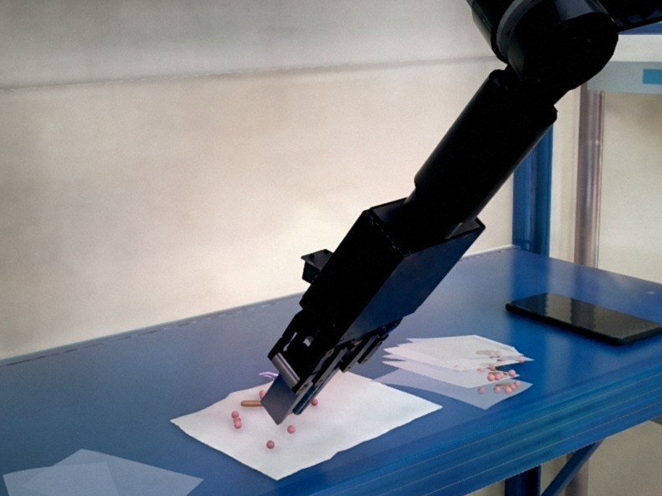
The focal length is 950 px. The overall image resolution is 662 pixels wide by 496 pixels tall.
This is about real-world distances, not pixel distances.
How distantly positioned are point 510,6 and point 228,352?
50.4cm

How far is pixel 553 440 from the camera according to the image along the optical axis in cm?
79.2

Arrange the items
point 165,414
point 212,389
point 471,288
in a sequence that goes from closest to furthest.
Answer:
point 165,414, point 212,389, point 471,288

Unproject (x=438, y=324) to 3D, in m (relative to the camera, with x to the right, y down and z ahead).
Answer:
(0.111, 0.080, 0.989)

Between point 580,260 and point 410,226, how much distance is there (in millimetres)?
834

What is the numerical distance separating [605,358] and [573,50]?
0.442 meters

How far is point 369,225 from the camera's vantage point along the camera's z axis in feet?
1.914

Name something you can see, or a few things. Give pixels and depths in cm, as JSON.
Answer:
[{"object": "translucent bag", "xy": [485, 346], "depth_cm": 85.8}, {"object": "black phone", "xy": [580, 314], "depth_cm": 98.5}]

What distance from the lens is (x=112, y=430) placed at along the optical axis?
2.462ft

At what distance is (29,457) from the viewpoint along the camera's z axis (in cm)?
70.7

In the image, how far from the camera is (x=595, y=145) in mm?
1325

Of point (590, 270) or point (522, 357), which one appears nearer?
point (522, 357)

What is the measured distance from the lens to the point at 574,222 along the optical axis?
137.3 cm

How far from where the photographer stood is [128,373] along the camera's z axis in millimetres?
871

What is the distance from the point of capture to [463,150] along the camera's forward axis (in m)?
0.555

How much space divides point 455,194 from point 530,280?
1.981ft

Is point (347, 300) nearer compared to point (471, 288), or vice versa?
point (347, 300)

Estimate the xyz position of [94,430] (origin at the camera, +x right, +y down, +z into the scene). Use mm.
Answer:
(-189, 146, 751)
